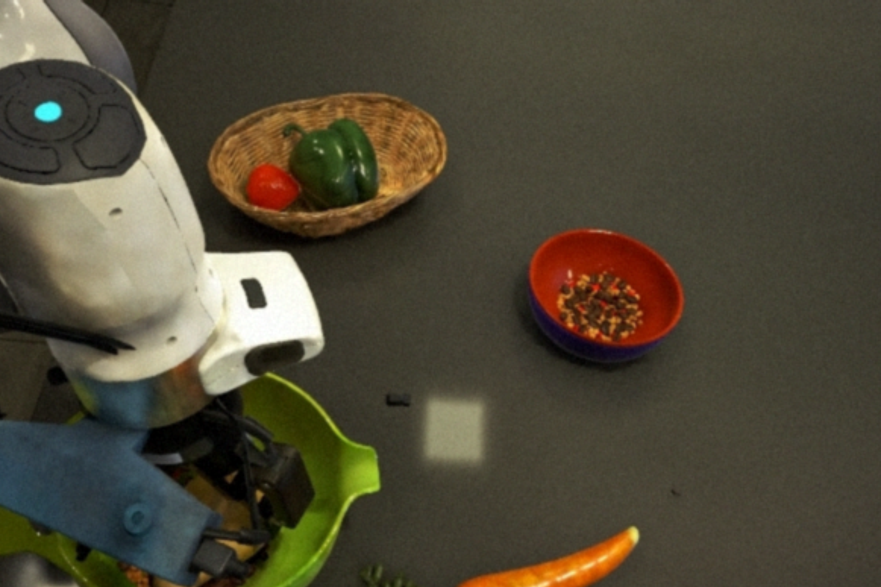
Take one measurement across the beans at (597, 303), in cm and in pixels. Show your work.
True size ~ 7.9 cm
Opposite edges: (561, 289), (642, 322)
Apparent size = sqrt((642 - 561)**2 + (322 - 289)**2) = 87 px
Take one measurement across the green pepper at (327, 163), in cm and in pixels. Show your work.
True size ~ 7.9 cm
Opposite edges: (289, 170), (375, 156)
Apparent size = sqrt((375 - 289)**2 + (170 - 156)**2) = 87 px
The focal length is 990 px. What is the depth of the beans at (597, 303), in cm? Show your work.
Distance from the camera = focal length * true size / apparent size = 990 * 7.9 / 87 = 89.9 cm
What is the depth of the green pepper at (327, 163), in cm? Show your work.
Distance from the camera = focal length * true size / apparent size = 990 * 7.9 / 87 = 89.9 cm
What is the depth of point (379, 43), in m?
1.137
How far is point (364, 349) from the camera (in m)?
0.834
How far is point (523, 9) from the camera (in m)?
1.230
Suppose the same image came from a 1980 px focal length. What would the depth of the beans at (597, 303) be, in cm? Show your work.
Distance from the camera = focal length * true size / apparent size = 1980 * 7.9 / 87 = 179.8 cm
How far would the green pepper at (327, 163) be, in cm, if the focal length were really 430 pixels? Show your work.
Distance from the camera = focal length * true size / apparent size = 430 * 7.9 / 87 = 39.0 cm
